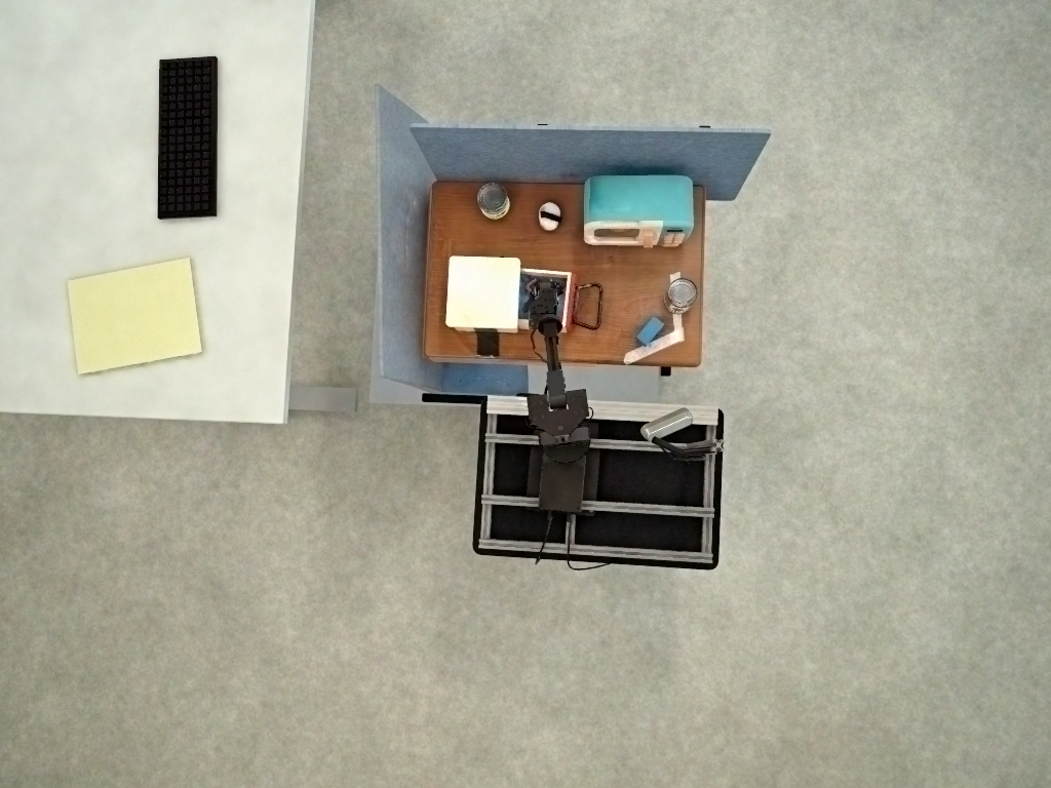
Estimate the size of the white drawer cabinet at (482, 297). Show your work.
Physical size ~ 21.8 cm
Endpoints: (480, 354), (484, 256)
Apparent size = sqrt((484 - 480)**2 + (354 - 256)**2) = 98 px
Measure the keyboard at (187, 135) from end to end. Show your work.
Physical size ~ 36.0 cm
Endpoints: (187, 57), (187, 218)
Apparent size = 218 - 57 = 161 px
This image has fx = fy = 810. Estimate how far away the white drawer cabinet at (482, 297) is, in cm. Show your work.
Distance from the camera = focal length * physical size / apparent size = 810 * 21.8 / 98 = 180.2 cm
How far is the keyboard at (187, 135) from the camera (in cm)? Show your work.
Distance from the camera = focal length * physical size / apparent size = 810 * 36.0 / 161 = 181.1 cm
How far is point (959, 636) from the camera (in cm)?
226.2
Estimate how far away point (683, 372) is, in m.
2.381
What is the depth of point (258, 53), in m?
1.795
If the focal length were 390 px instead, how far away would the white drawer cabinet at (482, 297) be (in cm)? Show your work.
Distance from the camera = focal length * physical size / apparent size = 390 * 21.8 / 98 = 86.8 cm
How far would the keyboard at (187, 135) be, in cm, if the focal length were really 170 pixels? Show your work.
Distance from the camera = focal length * physical size / apparent size = 170 * 36.0 / 161 = 38.0 cm
